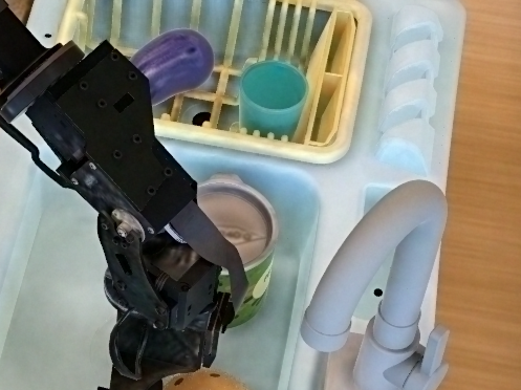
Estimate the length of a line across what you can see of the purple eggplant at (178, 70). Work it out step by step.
Physical span: about 3.8 cm
Edge pixels: (161, 34), (189, 91)
Apparent span = sqrt((189 - 161)^2 + (91 - 34)^2) = 64 px
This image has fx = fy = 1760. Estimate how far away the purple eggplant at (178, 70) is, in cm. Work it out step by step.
Depth = focal length * physical span / apparent span = 1760 * 3.8 / 64 = 104.5 cm
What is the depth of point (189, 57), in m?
1.070
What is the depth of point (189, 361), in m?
0.903
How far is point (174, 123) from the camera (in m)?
1.017
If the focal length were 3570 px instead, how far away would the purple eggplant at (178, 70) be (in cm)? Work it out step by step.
Depth = focal length * physical span / apparent span = 3570 * 3.8 / 64 = 212.0 cm
